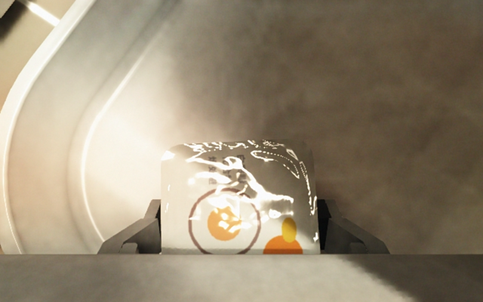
**The spot at x=473, y=80 - right of the hand or not? (yes/no)**
yes

**I want to know the distance between the gripper fingertips and the spot at x=444, y=112. I need it in cm. Just the number.**
13.6

**Tell me how much farther the gripper must advance to line up with the spot at x=473, y=80. I need it in cm. Just the number.**
6.6

**Fingertips to the spot at x=84, y=167: how far (cm)? Just the number.**
10.2

